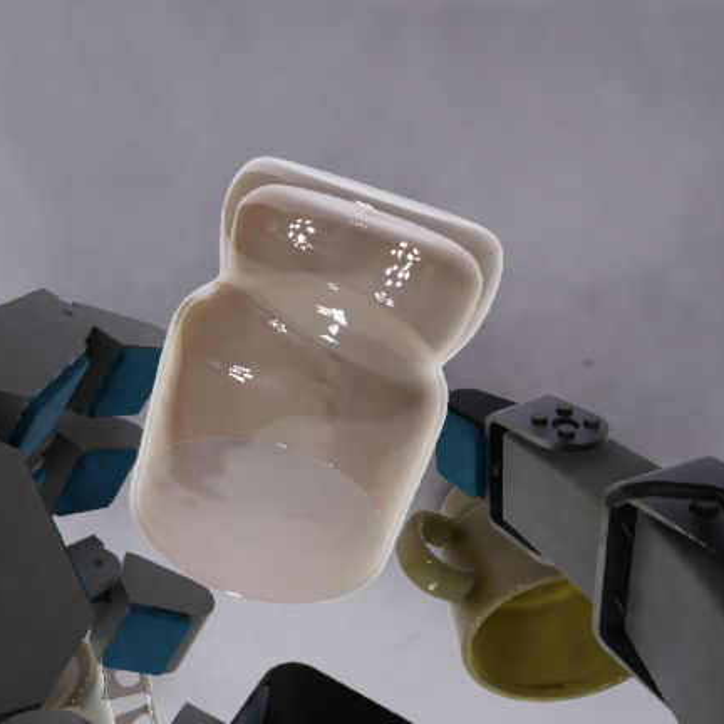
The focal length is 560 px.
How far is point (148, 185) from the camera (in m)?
0.208
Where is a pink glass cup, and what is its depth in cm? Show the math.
Location: (324, 483)
Edges: (220, 591), (380, 189)
Size in the image = √((380 - 220)² + (591 - 189)²) = 433 px
True size ≈ 9.6 cm
Depth = focal length × true size / size in the image = 560 × 9.6 / 433 = 12.4 cm
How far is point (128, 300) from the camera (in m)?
0.230
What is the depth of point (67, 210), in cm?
21.1
